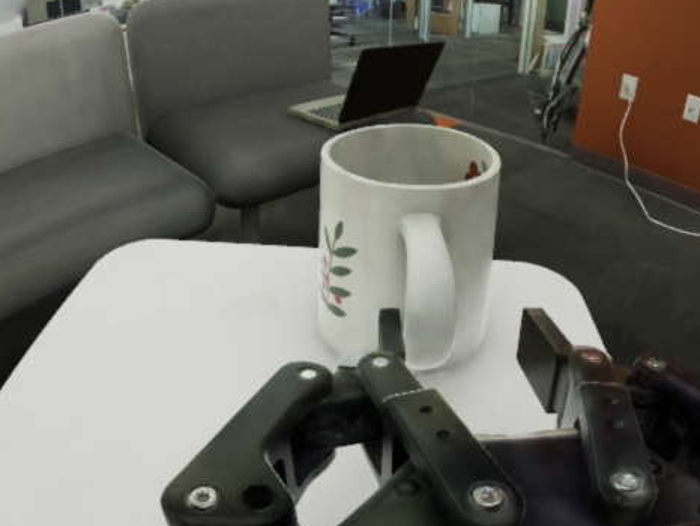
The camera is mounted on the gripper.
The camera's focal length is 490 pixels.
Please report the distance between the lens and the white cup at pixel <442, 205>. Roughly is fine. 8in.
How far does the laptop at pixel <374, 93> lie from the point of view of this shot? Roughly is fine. 43in.
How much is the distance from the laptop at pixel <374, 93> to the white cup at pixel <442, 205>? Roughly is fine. 39in.
